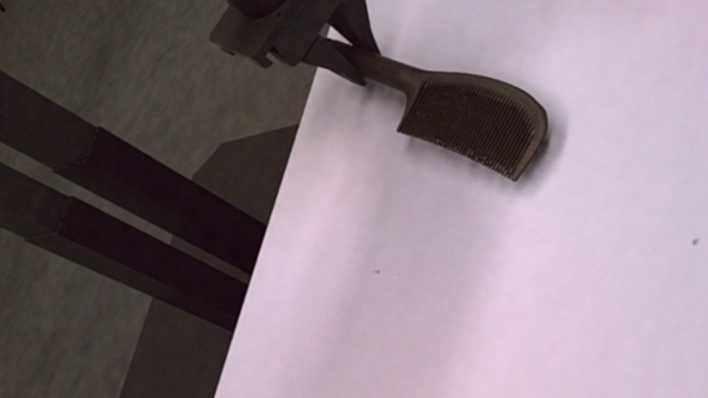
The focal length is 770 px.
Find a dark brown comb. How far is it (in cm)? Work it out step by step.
Pixel: (489, 121)
Opposite edges: (414, 137), (442, 71)
Size in pixels = √((442 − 414)² + (137 − 71)²) = 72 px
Actual size ≈ 4.6 cm
Depth = focal length × actual size / size in pixels = 770 × 4.6 / 72 = 49.2 cm
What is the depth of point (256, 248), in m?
1.102
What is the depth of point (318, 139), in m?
0.587
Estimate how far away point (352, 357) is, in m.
0.475
